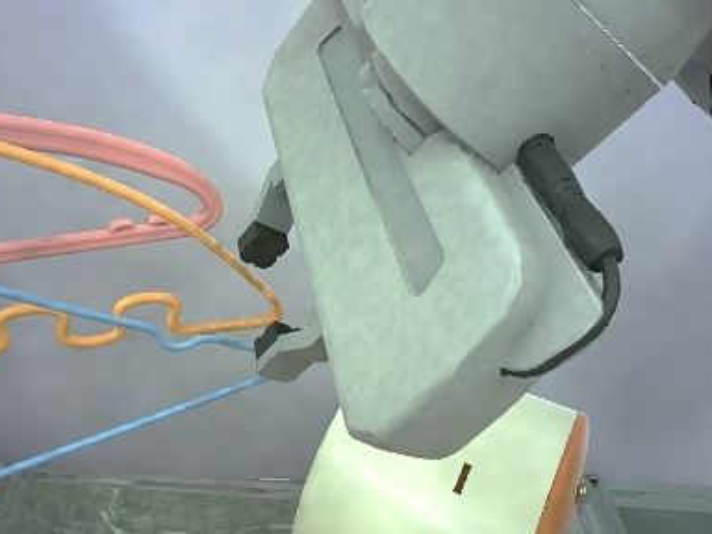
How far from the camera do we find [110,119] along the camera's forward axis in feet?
2.019

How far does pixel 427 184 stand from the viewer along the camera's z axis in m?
0.198

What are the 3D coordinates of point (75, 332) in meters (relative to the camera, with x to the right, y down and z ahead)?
(-0.312, 0.073, 0.721)

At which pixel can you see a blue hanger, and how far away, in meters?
[128, 323], 0.283 meters

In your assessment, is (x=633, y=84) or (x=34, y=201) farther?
(x=34, y=201)

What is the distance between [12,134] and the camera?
1.210ft

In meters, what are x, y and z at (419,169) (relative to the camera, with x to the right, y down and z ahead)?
(0.020, -0.030, 0.203)

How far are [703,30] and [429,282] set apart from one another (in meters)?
0.104

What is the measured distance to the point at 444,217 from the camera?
0.188 metres

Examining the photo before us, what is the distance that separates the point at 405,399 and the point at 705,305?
2.158 ft

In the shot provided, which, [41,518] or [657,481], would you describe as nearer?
[41,518]

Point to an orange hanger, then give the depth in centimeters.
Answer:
(171, 217), 33.2 centimeters

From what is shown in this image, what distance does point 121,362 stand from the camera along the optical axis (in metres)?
0.741

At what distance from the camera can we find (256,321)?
1.273 ft

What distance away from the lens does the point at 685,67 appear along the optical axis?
242mm

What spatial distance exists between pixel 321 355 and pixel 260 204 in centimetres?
8.4

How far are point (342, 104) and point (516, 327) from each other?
12.5cm

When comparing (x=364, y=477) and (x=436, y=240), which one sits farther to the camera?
(x=364, y=477)

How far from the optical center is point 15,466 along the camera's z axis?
0.913 feet
